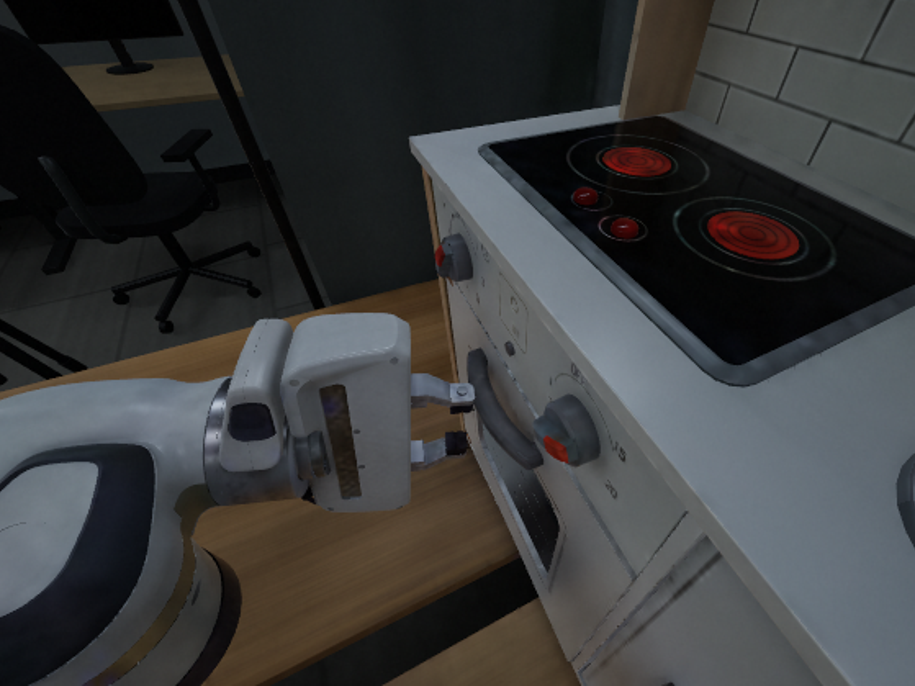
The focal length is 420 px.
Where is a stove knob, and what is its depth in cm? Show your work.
Location: (558, 434)
Opposite edges: (550, 401), (581, 464)
Span in the image = √((581 − 550)² + (464 − 401)²) = 70 px
Real span ≈ 3.8 cm
Distance from the camera = focal length × real span ÷ span in the image = 420 × 3.8 ÷ 70 = 22.8 cm
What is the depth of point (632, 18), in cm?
69.7
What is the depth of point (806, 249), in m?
0.25
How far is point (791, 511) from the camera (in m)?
0.14
